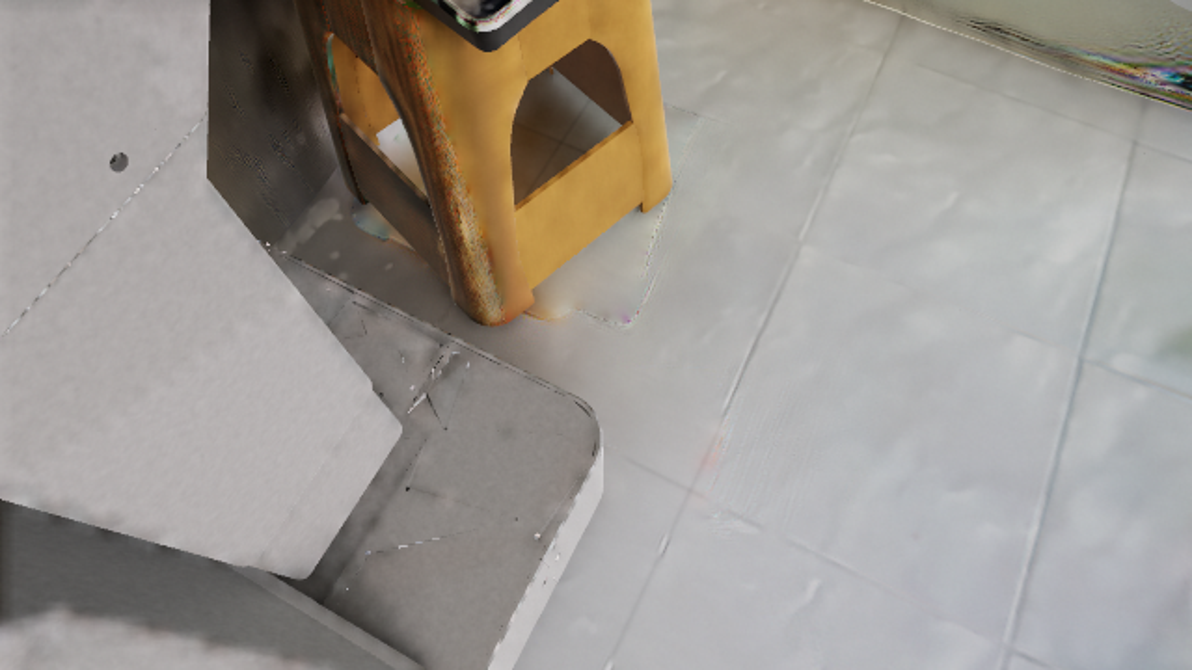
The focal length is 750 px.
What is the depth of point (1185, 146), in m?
1.135
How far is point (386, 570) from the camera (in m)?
0.665
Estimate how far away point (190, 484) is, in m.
0.412
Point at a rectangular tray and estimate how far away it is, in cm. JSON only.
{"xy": [513, 21], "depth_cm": 59.7}
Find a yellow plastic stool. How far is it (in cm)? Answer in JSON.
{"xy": [470, 216], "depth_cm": 83.6}
